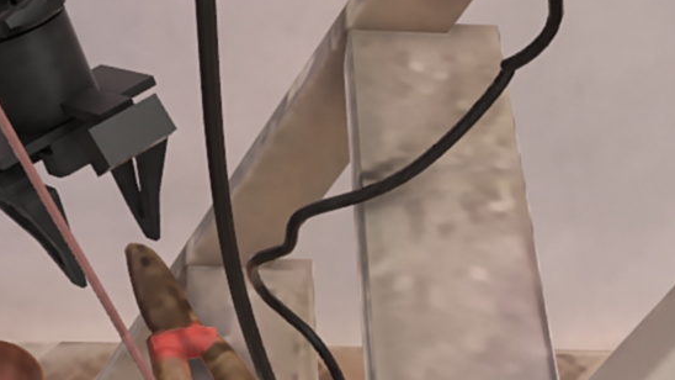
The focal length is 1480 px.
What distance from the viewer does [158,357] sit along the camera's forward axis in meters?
0.884

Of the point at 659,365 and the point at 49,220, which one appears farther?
the point at 49,220

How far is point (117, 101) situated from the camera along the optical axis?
763mm

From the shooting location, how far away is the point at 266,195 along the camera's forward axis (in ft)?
2.951

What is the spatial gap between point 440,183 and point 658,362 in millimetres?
282

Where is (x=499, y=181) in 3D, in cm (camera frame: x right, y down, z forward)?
(7.9, -0.4, 72.6)

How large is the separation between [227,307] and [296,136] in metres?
0.139

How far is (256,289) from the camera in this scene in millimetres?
815

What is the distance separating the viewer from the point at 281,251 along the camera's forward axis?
2.416ft

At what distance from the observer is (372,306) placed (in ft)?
2.190

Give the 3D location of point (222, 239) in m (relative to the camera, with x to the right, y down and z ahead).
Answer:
(-0.040, 0.017, 0.507)

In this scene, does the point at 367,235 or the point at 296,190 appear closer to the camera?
the point at 367,235

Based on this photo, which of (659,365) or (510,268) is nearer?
(659,365)

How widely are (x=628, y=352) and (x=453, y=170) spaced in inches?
10.70

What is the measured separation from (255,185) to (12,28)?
18.7cm

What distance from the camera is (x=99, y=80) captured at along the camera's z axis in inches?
33.70

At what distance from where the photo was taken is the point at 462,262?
69.0cm
